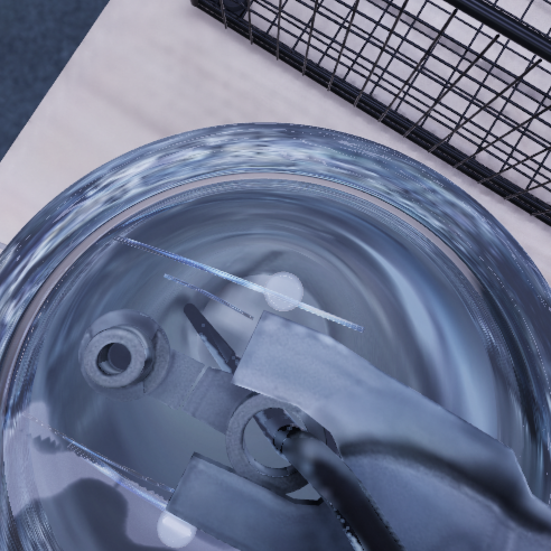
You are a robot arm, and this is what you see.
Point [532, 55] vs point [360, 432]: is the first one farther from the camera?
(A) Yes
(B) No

(A) Yes

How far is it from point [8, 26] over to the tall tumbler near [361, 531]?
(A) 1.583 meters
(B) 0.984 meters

(B) 0.984 meters

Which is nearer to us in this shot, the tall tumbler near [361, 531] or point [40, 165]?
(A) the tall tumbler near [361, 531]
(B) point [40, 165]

(A) the tall tumbler near [361, 531]

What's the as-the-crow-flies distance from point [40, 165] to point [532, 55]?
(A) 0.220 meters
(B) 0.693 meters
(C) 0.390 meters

(A) 0.220 meters

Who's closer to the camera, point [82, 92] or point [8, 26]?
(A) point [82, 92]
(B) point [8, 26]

(A) point [82, 92]

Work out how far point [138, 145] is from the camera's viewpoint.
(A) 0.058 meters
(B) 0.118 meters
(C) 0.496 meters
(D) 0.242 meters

(D) 0.242 meters

